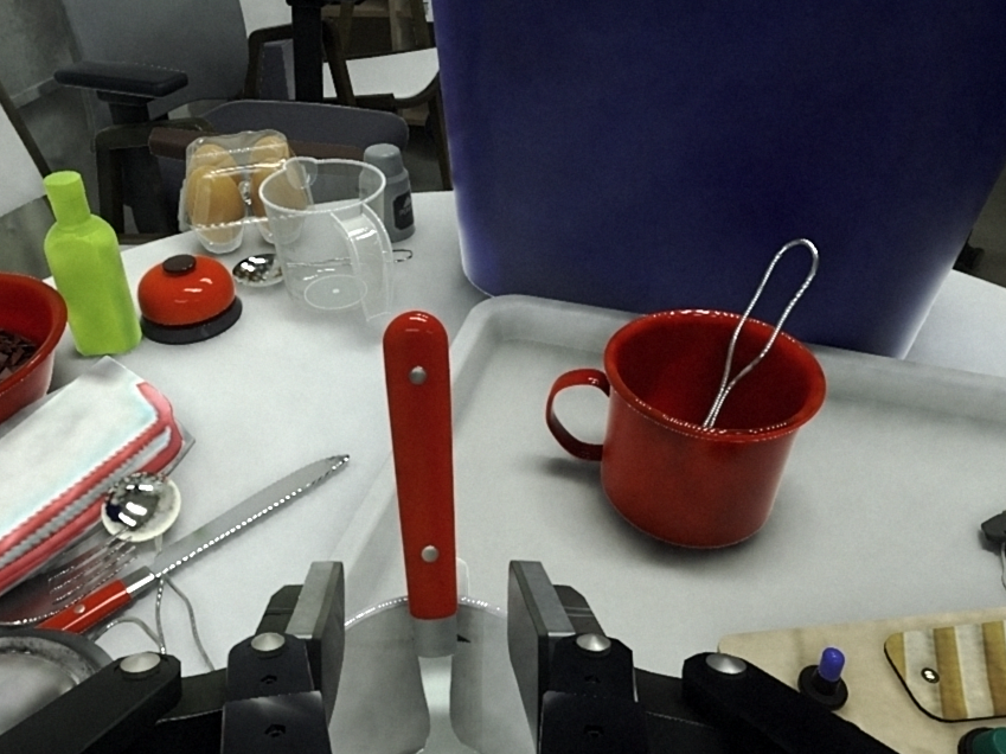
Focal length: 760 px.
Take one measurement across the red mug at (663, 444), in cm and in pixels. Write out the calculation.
Real span ≈ 11.0 cm
Endpoints: (627, 520), (726, 313)
Apparent span = √((726 - 627)² + (520 - 313)²) = 229 px
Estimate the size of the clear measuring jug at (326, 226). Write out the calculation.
Real span ≈ 11.1 cm
Endpoints: (319, 160), (336, 312)
Apparent span = √((336 - 319)² + (312 - 160)²) = 153 px
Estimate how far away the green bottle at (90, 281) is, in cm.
48.5
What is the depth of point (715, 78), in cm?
37.4
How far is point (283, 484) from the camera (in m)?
0.40
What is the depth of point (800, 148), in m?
0.37
